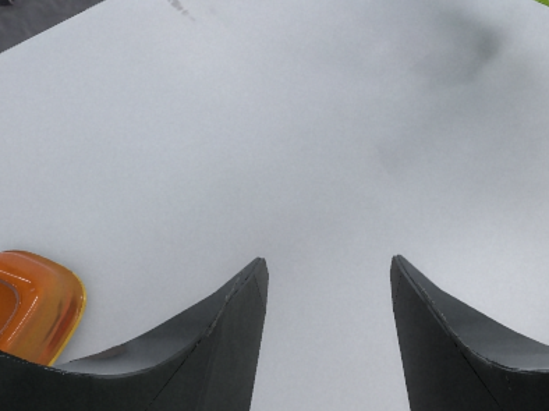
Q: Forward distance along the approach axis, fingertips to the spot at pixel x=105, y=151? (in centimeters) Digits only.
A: 22.2
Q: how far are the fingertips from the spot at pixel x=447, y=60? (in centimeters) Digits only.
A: 41.0
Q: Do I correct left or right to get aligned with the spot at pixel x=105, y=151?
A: left
